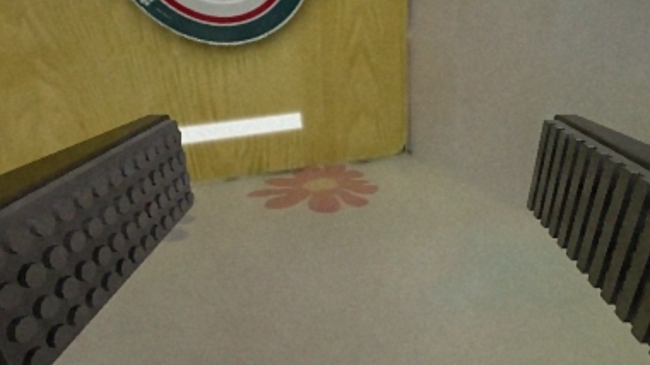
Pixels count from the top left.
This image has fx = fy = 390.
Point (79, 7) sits 42.0 centimeters from the gripper's fingertips.
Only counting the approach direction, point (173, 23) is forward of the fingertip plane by 32.0 centimeters.
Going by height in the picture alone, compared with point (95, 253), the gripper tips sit higher.
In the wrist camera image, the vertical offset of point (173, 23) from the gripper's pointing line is 2.3 centimeters up.
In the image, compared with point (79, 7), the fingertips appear lower.
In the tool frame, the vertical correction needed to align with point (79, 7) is 3.6 centimeters up.
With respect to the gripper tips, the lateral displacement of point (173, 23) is 18.8 centimeters left.
